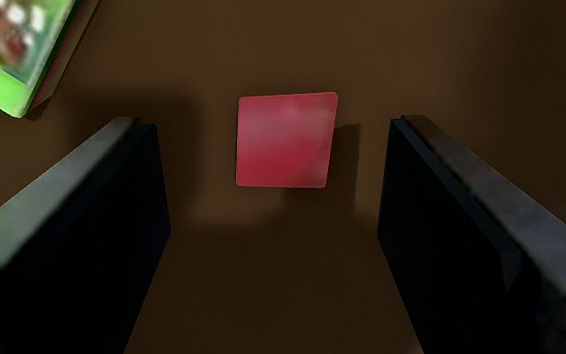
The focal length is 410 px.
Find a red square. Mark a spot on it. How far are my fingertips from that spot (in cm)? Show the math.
Where the fingertips would meet: pixel (272, 178), depth: about 7.7 cm
Red square: pixel (302, 129), depth: about 9.5 cm
Ahead = object depth - fingertip depth = 9.5 - 7.7 = 1.8 cm
Right of the fingertips: about 0.7 cm
Down from the fingertips: about -1.1 cm
Distance = sqrt(ahead^2 + right^2 + down^2) = sqrt(1.8^2 + 0.7^2 + (-1.1)^2) = 2.2 cm
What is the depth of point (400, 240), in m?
0.066
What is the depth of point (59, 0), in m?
0.081
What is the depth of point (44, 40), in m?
0.084
